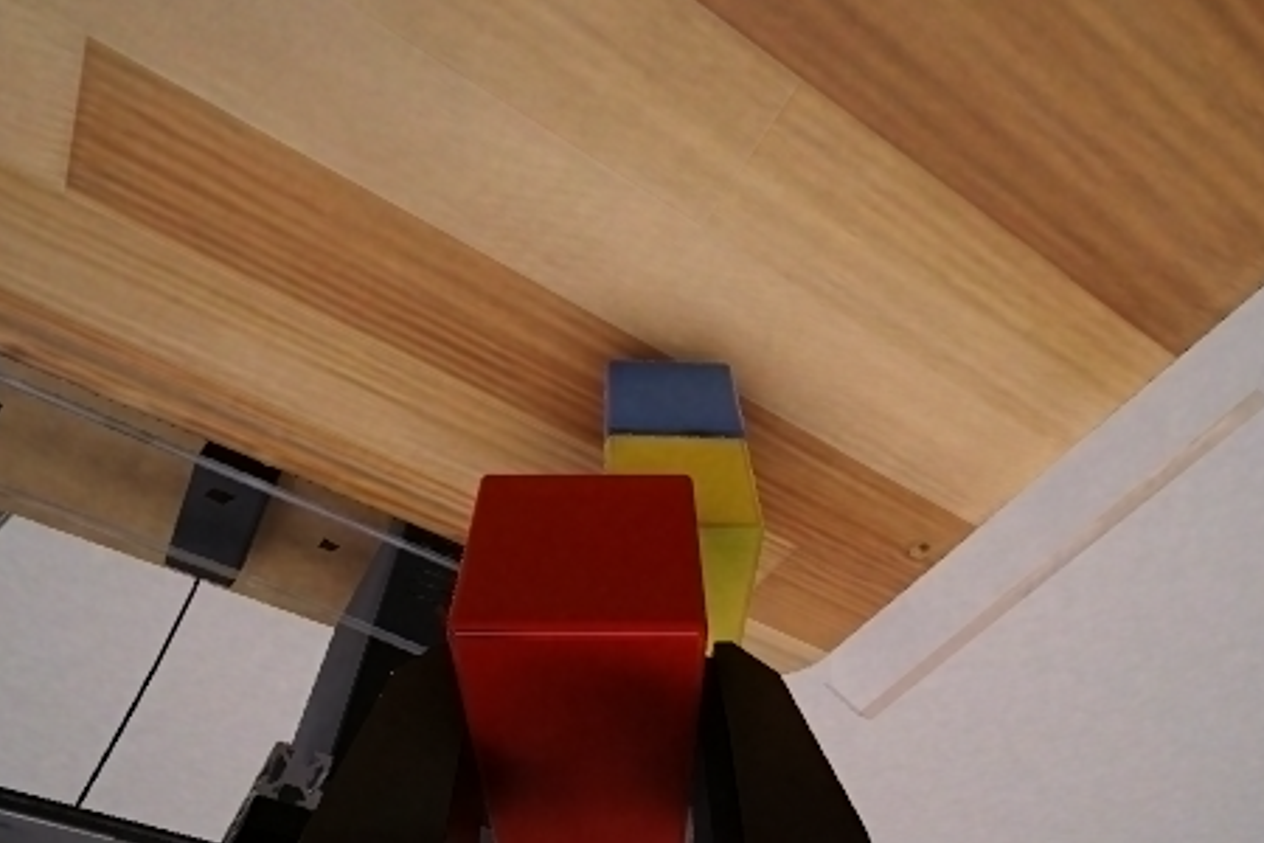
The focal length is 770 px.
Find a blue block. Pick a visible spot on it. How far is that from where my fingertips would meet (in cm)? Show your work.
Where the fingertips would meet: pixel (589, 686), depth: about 11.9 cm
Blue block: pixel (681, 397), depth: about 16.3 cm
Forward = object depth - fingertip depth = 16.3 - 11.9 = 4.4 cm
Right of the fingertips: about 1.8 cm
Down from the fingertips: about -5.0 cm
Straight-line distance = sqrt(forward^2 + right^2 + down^2) = sqrt(4.4^2 + 1.8^2 + (-5.0)^2) = 6.9 cm
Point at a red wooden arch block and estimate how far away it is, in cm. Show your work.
Pixel: (549, 571)
Edges: (455, 672), (705, 672)
Span in pixels = 705 - 455 = 250 px
True span: about 2.9 cm
Distance from the camera = focal length * true span / span in pixels = 770 * 2.9 / 250 = 8.9 cm
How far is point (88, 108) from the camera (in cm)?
14.4
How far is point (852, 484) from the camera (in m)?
0.200
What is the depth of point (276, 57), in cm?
13.9
